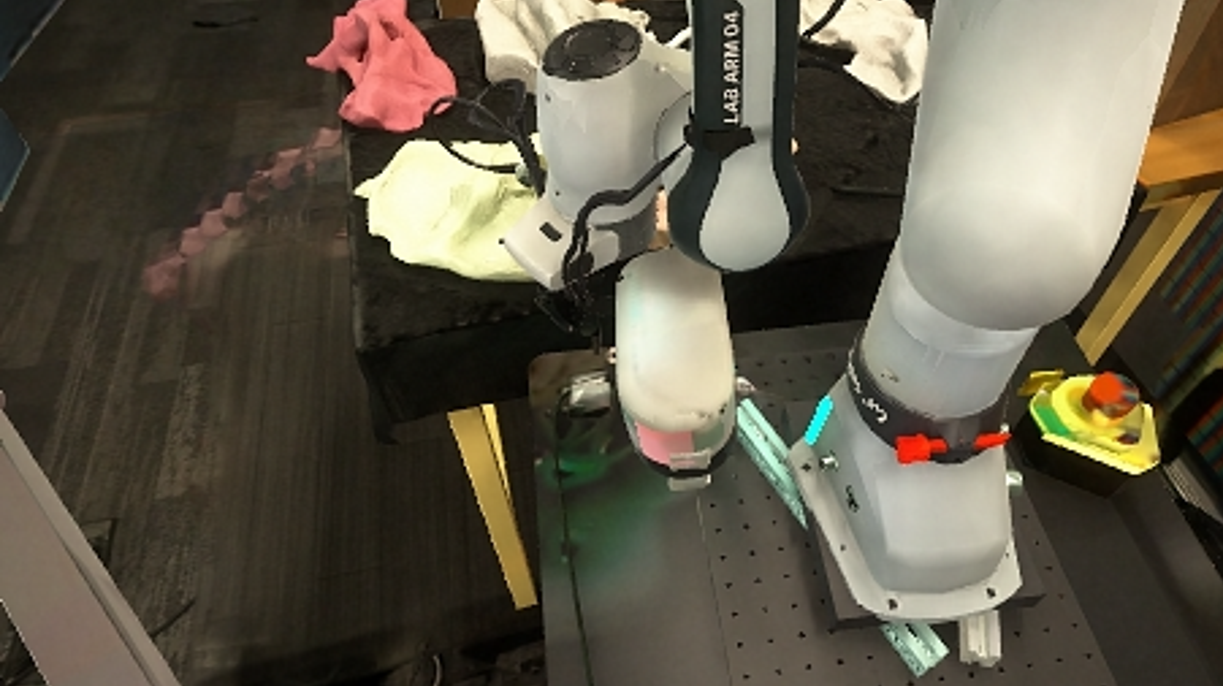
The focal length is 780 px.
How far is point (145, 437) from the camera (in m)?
1.692
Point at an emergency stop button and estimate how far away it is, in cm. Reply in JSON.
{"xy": [1102, 435], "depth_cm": 70.7}
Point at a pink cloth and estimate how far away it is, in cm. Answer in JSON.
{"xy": [386, 74], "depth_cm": 98.4}
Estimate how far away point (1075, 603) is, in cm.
67.7
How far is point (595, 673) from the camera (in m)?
0.634
